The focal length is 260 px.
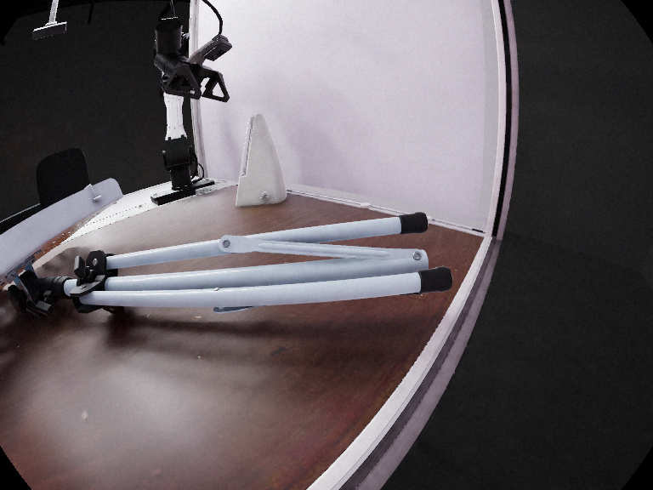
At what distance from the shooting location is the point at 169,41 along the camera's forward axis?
35.0 cm

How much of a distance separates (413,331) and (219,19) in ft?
1.92

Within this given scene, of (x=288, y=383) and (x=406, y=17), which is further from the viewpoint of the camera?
(x=406, y=17)

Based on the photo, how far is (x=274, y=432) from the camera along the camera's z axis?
0.412ft

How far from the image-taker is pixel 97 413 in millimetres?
110

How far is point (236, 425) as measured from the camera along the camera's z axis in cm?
12.8

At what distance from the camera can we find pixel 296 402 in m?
0.15

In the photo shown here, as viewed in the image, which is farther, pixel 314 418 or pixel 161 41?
pixel 161 41

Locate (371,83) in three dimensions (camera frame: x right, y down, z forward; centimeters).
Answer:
(8.3, -30.0, 42.4)

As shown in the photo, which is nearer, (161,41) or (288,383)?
(288,383)

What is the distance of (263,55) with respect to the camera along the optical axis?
56.3 centimetres

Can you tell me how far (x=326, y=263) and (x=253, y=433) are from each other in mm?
123

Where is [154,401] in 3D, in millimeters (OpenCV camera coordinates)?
(-120, 109, 134)

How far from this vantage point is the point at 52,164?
109.7 centimetres

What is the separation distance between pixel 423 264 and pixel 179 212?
56.3 cm

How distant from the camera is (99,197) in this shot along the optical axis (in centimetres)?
28.8

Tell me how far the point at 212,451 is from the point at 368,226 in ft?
0.60
